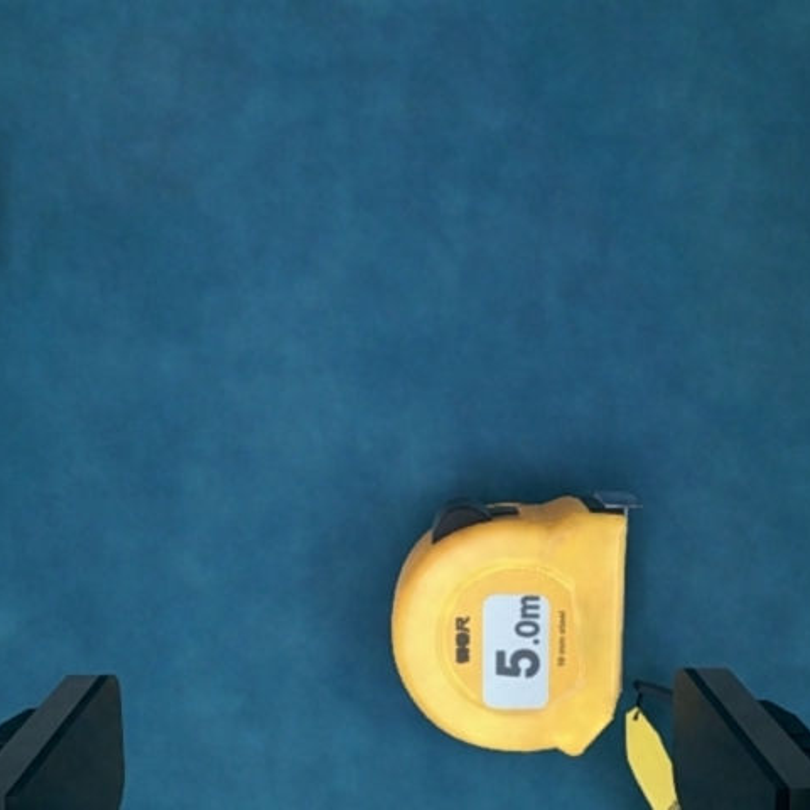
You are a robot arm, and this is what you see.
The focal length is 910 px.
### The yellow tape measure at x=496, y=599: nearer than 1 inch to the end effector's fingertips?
No.

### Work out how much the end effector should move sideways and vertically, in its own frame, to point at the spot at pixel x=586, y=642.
Right 1.9 inches, down 0.9 inches.

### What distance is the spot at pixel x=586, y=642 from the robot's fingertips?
4.0 inches.

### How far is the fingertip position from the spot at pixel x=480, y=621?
3.6 inches.

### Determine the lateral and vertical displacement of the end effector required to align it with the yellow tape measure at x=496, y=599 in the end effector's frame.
Right 1.0 inches, down 0.4 inches.

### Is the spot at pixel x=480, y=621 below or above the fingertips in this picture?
Above.

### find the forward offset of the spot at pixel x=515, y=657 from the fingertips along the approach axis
3.4 inches.

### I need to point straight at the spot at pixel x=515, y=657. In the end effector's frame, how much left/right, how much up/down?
Right 1.2 inches, down 1.0 inches.

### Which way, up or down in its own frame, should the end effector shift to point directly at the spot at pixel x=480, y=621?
Down.

